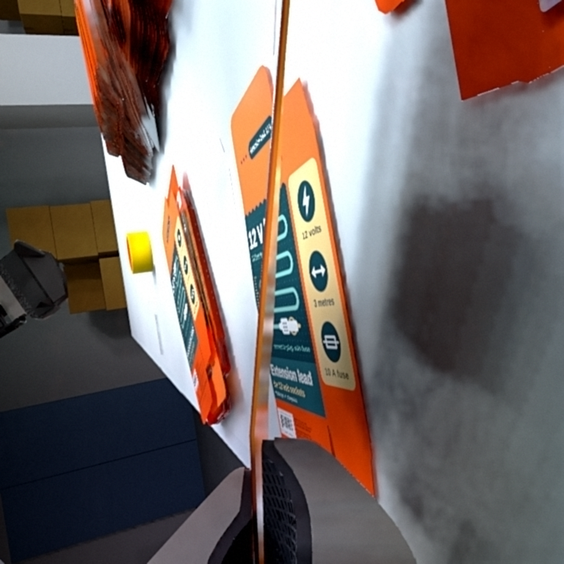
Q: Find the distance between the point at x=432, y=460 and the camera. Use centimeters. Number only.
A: 20.7
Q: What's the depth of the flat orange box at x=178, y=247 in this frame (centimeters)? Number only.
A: 61.4
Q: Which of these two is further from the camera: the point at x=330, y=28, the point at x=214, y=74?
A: point at x=214, y=74
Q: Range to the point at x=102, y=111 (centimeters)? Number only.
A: 77.1
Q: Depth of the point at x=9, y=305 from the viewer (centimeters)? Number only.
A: 39.4
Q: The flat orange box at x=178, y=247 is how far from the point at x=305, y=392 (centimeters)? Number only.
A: 34.3
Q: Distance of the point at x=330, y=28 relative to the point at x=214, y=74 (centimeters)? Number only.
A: 22.0
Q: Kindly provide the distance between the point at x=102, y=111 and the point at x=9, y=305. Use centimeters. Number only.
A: 47.9
